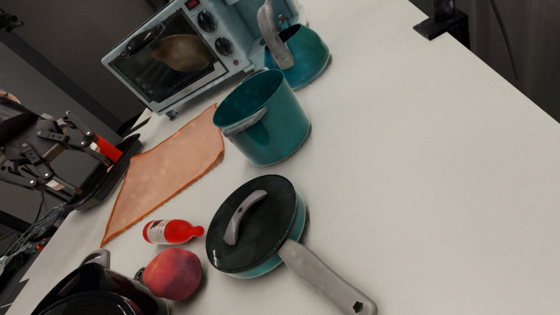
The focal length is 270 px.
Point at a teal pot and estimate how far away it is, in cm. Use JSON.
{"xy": [248, 112], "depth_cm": 41.3}
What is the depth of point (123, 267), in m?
0.40
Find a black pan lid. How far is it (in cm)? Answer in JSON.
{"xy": [243, 234], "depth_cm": 26.0}
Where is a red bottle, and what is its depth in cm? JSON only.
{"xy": [153, 234], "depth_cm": 35.3}
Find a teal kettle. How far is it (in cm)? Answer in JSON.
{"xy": [300, 50], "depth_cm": 44.0}
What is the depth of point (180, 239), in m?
0.34
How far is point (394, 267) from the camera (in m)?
0.20
